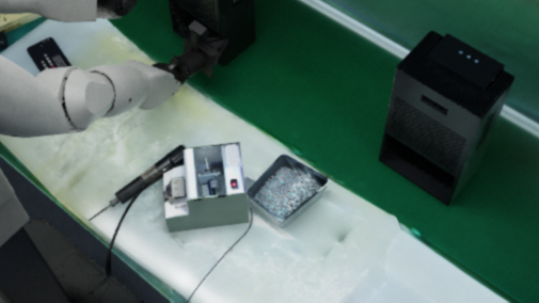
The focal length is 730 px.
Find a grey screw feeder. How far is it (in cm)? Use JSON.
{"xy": [194, 175], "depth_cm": 152.1}
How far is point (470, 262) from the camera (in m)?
1.58
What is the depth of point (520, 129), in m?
1.78
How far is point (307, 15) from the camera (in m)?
2.01
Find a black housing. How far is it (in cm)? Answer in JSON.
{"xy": [443, 79], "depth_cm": 142.8}
